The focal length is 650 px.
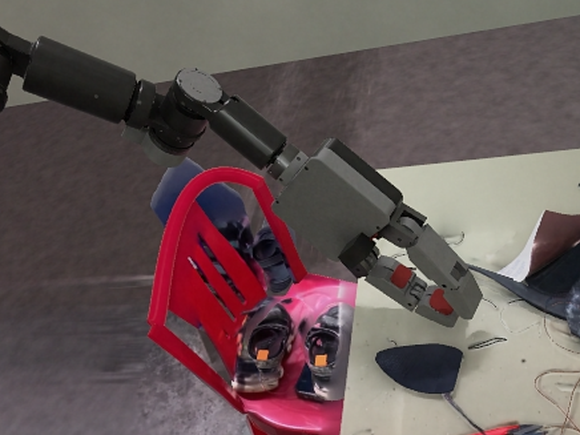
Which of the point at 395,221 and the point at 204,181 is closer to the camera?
the point at 395,221

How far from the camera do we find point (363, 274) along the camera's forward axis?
814 millimetres

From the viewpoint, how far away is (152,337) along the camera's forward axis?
0.957 meters

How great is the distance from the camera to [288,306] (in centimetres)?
116.0

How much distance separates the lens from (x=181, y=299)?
105.5cm

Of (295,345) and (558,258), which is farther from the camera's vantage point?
(295,345)

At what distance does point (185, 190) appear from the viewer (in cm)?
114.5

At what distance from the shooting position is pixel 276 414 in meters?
1.074

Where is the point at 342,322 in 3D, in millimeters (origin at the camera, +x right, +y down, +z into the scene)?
(87, 175, 1073)

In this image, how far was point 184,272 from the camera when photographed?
108.2 cm

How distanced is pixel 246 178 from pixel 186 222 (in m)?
0.137

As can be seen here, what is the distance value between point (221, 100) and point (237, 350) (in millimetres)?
521

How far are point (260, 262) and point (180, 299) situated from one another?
0.726ft

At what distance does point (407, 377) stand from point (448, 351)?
6.0 centimetres

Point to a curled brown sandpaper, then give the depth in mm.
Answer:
(548, 229), 873 mm

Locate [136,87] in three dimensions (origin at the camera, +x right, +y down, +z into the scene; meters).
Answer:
(-0.180, -0.152, 0.760)

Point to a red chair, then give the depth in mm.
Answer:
[321, 422], 1041 mm

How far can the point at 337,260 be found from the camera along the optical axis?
820mm

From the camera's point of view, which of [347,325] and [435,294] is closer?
[435,294]
